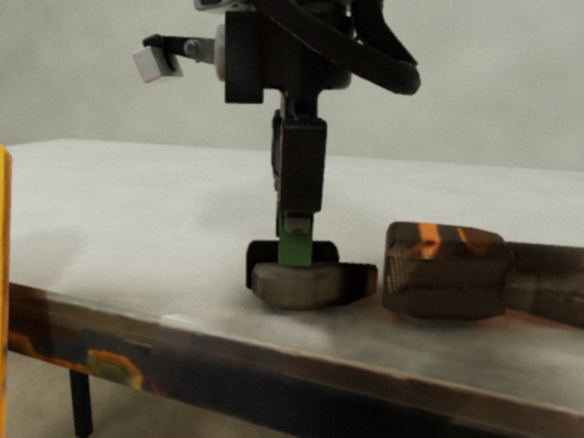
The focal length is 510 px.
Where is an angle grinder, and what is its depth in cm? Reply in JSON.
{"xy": [528, 274], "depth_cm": 34.5}
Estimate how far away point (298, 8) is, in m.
0.256
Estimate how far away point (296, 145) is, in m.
0.308
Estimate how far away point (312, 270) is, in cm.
38.0
